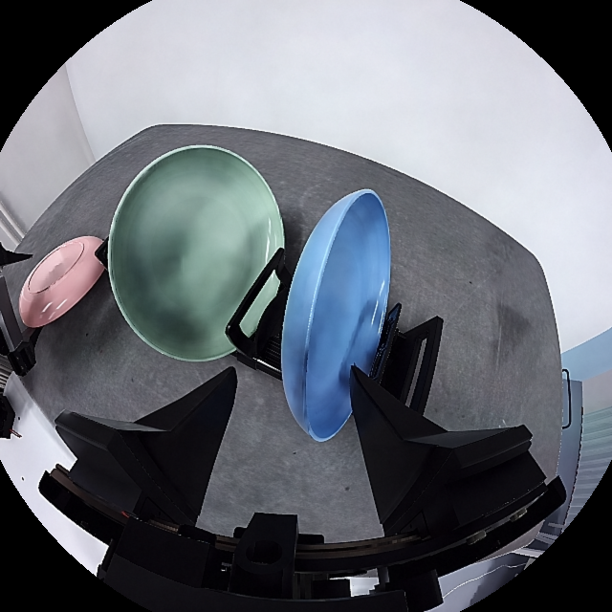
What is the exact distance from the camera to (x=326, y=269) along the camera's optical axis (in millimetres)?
158

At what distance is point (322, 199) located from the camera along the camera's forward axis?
395 millimetres

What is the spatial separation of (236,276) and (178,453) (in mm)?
210

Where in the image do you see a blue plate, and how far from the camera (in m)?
(338, 279), 0.180 m

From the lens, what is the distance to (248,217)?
24.7 centimetres

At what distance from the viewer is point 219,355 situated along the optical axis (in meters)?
0.211

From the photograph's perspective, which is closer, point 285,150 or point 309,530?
point 309,530

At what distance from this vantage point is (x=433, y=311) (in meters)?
0.321

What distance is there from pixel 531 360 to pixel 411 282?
12.69 inches

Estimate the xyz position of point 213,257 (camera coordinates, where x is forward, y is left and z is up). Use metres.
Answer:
(0.218, 0.091, 0.048)

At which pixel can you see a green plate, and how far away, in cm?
(174,275), 18.4 cm

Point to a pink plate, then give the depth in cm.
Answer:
(40,300), 16.5 cm

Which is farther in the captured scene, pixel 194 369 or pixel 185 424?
pixel 194 369

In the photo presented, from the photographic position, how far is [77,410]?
0.181 meters

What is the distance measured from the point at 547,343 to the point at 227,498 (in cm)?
67.0

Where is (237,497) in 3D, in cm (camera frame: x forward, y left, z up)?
(18.3, 7.2, -20.2)

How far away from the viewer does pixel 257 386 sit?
243mm

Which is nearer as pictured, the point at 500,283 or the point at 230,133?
the point at 500,283

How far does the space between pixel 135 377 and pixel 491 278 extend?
0.623 m

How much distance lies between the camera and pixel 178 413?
67 mm
